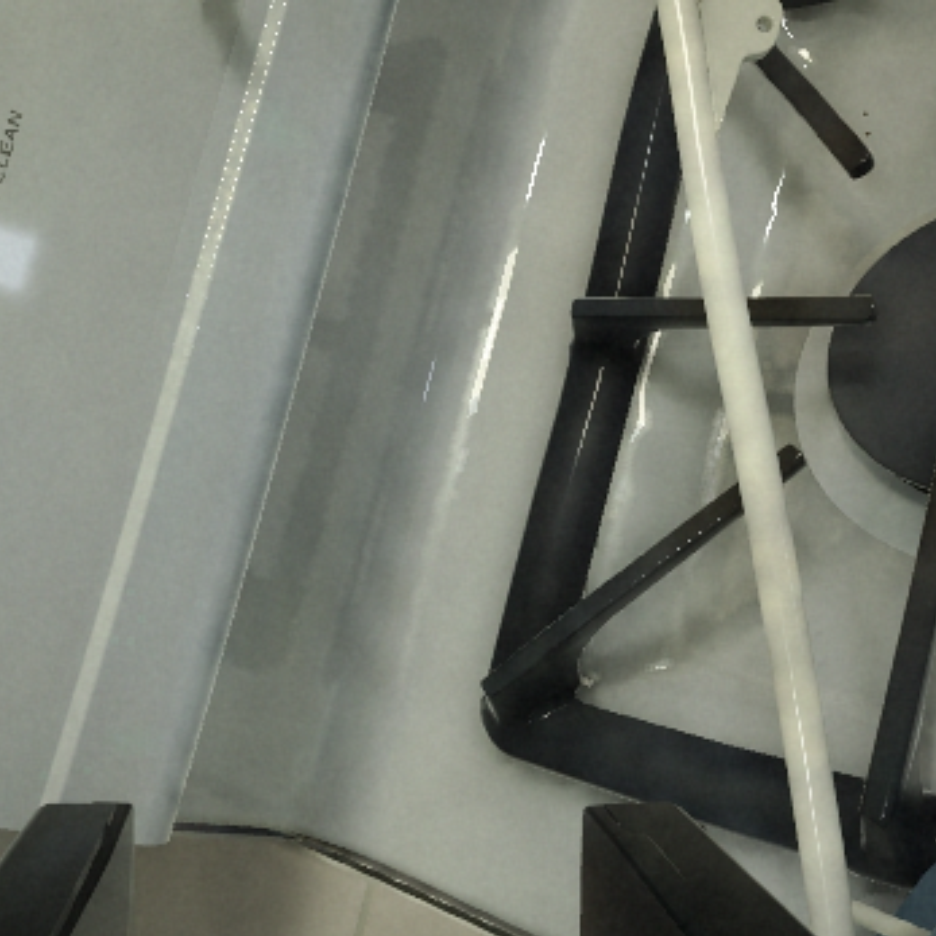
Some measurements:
Query: find the forward offset of the surface at (511,565) from the fingertips along the gripper's pointing direction
Result: 24.7 centimetres forward.
Query: Teleop here — fingers closer to the grate seen at (554,718) or the white hanger seen at (702,87)?
Result: The white hanger is the nearer one.
Query: How long is a straight line from the fingertips to the surface at (842,535)?
Result: That's about 24.6 centimetres.
Query: gripper has to go left to reach the surface at (511,565)?
Result: Nope
